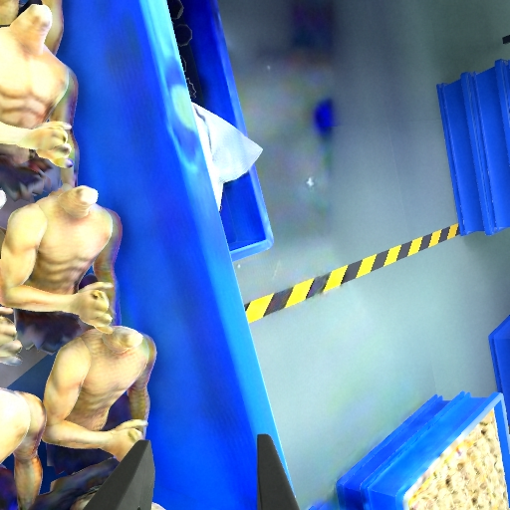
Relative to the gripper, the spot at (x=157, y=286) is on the left.
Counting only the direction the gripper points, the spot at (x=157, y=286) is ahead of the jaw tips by 186 mm.
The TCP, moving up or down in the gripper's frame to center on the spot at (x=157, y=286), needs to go 67 mm down.
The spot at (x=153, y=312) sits 212 mm from the gripper's fingertips.
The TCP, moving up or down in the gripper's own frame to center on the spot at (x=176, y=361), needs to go 116 mm down.
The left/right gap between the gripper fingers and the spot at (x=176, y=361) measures 41 mm to the left.
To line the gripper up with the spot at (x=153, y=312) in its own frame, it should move 57 mm to the left and 88 mm down.
